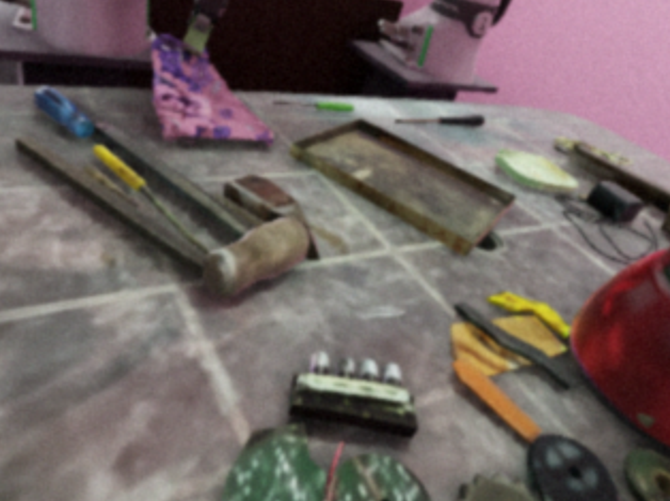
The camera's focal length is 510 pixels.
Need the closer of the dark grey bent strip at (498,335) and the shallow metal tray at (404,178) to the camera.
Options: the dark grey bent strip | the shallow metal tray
the dark grey bent strip
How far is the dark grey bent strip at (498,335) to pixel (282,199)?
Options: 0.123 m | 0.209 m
0.209 m
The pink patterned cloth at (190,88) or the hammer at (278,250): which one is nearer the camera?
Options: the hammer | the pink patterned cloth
the hammer
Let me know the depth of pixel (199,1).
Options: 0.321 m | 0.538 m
0.538 m
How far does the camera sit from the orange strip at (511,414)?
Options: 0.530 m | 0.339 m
0.339 m
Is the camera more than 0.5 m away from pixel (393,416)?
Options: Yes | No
No
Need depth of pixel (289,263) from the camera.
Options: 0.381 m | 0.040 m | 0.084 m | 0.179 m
0.381 m
